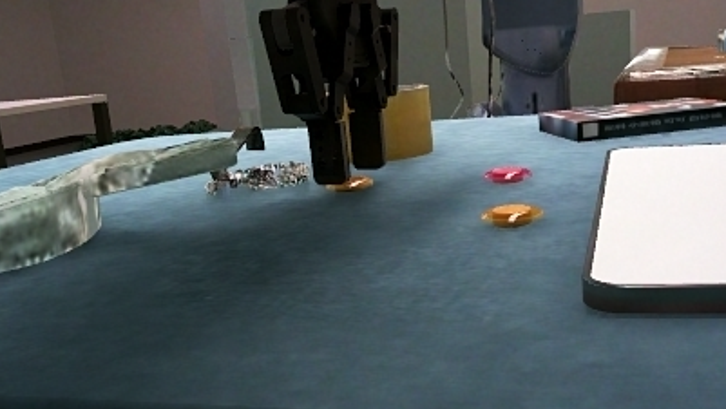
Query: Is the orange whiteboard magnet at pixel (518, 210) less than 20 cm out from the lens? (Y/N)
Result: N
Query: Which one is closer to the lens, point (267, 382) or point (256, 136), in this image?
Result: point (267, 382)
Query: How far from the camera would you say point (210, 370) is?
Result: 24.2 cm
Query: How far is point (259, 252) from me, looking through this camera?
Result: 38.1 cm
